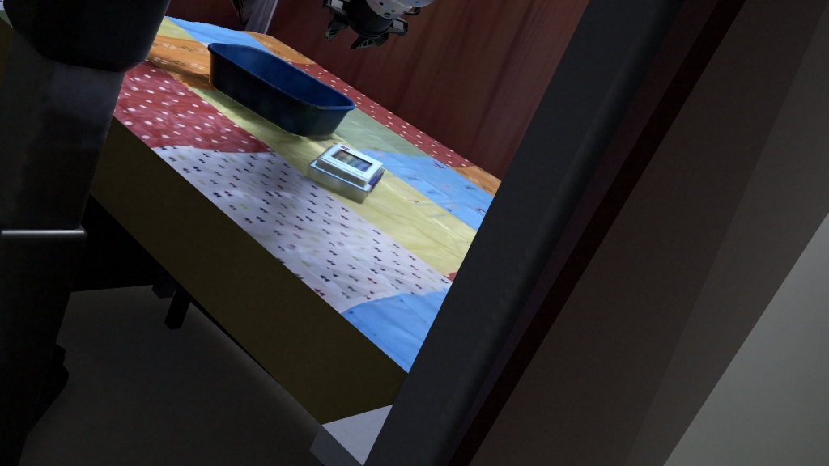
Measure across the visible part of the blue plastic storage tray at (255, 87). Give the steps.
Physical size ≈ 23.6 cm
Edges: (210, 53), (337, 126)
Size in pixels = √((337 − 210)² + (126 − 53)²) = 146 px
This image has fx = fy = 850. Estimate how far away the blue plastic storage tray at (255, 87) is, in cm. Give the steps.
Distance = focal length × physical size ÷ size in pixels = 850 × 23.6 ÷ 146 = 137.4 cm
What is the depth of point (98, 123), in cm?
100.2
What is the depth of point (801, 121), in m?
0.790
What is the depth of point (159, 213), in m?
1.081
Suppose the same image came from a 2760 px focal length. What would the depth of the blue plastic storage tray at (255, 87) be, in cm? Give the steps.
Distance = focal length × physical size ÷ size in pixels = 2760 × 23.6 ÷ 146 = 446.1 cm
